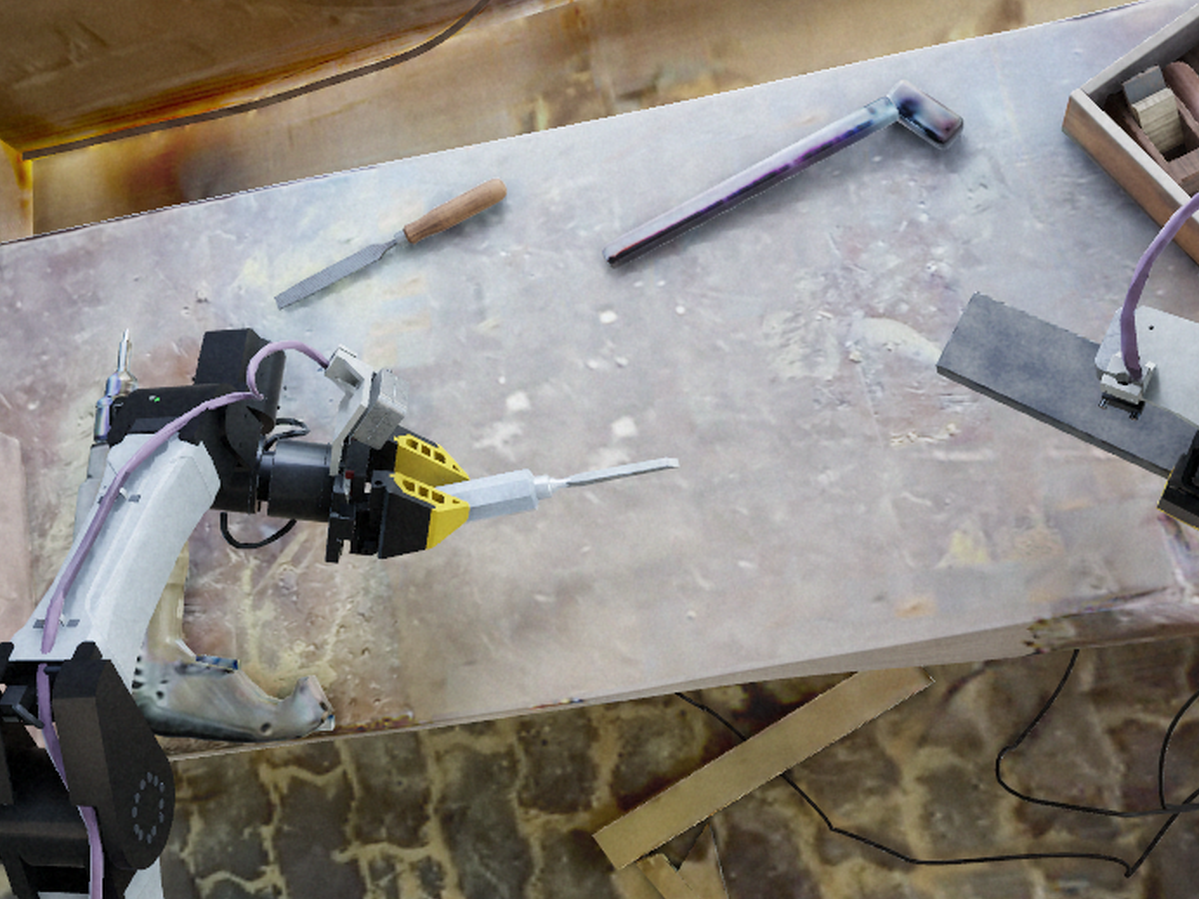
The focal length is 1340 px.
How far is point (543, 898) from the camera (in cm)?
161.0
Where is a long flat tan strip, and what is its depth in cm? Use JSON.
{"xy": [819, 719], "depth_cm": 156.3}
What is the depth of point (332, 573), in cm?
107.1
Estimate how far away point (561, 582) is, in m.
1.02
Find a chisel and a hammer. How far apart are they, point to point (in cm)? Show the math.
Chisel: pixel (524, 488), depth: about 96.7 cm
Hammer: pixel (859, 127), depth: about 104.7 cm
Offset in the image plane: about 37.7 cm
Depth offset = 104.7 - 96.7 = 8.0 cm
Total distance = sqrt(offset in the image plane^2 + depth offset^2) = sqrt(37.7^2 + 8.0^2) = 38.5 cm
